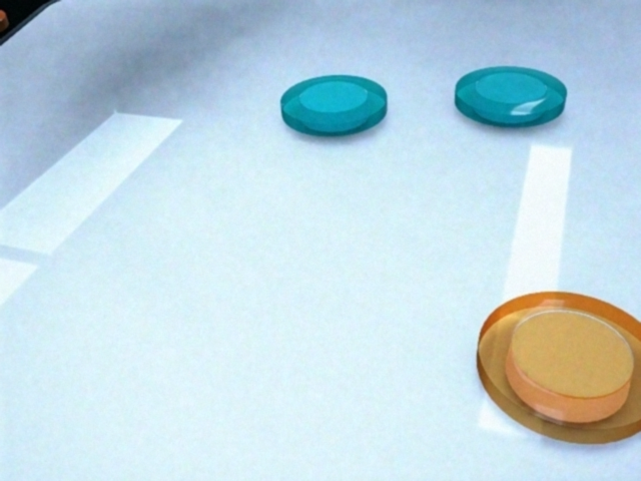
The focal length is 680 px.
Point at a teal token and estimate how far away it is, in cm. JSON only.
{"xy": [498, 87], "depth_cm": 17.7}
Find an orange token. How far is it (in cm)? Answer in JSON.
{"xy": [560, 353], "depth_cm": 10.5}
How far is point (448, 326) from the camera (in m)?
0.121
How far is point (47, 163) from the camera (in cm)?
17.4
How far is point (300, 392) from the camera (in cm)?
11.1
